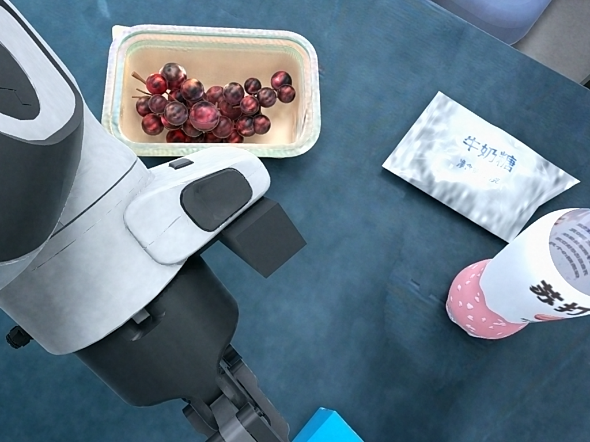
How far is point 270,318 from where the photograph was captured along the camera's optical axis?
17.39 inches

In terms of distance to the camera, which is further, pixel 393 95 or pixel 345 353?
pixel 393 95

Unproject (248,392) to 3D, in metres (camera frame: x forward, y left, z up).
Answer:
(0.274, 0.025, -0.092)

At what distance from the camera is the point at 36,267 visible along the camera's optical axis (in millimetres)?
195

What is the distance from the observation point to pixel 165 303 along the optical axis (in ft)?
0.735

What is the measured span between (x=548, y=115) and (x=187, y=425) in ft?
1.547

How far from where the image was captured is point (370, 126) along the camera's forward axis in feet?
1.701

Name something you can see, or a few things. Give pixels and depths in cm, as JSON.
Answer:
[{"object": "white packet", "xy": [432, 147], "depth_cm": 48.6}, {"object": "dark red grapes", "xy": [192, 110], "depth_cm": 44.3}]

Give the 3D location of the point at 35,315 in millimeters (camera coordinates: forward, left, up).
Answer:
(206, 105, -38)

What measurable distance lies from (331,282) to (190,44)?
0.253 metres

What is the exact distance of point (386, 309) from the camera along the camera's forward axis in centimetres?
45.4

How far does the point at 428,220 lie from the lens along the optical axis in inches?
19.21

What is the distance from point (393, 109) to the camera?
0.528 m

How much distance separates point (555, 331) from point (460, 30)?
0.339 metres

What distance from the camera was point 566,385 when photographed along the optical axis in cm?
44.4

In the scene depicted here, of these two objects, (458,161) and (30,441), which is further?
(458,161)

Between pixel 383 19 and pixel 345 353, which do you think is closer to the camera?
pixel 345 353

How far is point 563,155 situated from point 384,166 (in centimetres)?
19.9
